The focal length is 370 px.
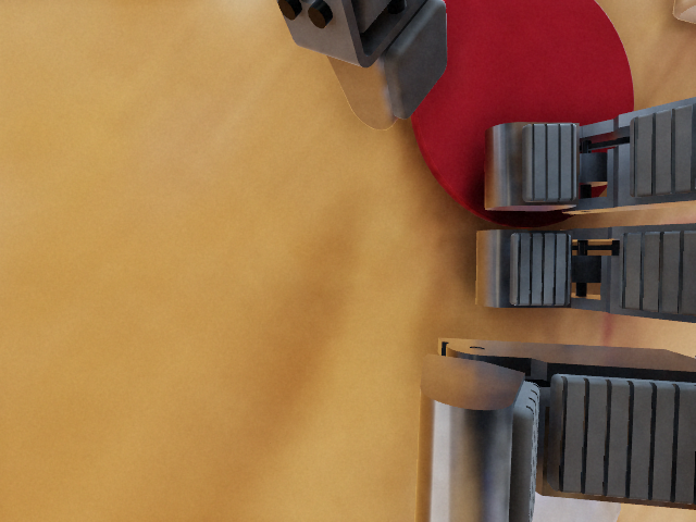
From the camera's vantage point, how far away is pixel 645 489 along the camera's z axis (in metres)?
0.06

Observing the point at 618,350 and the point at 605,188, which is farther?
the point at 605,188

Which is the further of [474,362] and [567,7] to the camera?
[567,7]

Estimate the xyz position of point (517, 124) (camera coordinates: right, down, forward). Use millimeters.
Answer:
(46, -37, 101)

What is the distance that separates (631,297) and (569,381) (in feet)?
0.17

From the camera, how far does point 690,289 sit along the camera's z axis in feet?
0.29

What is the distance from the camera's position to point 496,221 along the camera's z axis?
0.390 feet

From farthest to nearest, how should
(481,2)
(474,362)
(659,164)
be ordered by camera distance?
1. (481,2)
2. (659,164)
3. (474,362)

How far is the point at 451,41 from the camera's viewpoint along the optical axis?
0.11 meters

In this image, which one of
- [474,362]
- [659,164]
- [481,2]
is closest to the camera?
[474,362]

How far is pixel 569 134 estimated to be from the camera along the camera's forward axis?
100 millimetres

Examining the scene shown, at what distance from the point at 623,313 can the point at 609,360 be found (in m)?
0.04

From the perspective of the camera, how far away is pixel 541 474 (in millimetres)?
69

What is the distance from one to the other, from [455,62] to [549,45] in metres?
0.03

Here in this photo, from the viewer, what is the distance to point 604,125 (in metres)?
0.10

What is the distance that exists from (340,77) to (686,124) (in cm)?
8.2

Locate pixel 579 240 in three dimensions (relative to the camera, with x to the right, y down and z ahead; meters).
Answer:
(0.073, -0.006, 0.117)

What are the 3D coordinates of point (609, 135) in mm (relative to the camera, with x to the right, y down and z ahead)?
(75, -36, 107)

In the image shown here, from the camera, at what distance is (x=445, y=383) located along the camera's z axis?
0.187ft

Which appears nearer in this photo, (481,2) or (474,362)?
(474,362)

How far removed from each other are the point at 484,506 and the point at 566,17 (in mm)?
142

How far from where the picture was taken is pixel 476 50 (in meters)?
0.11

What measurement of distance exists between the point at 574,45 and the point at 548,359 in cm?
10.9
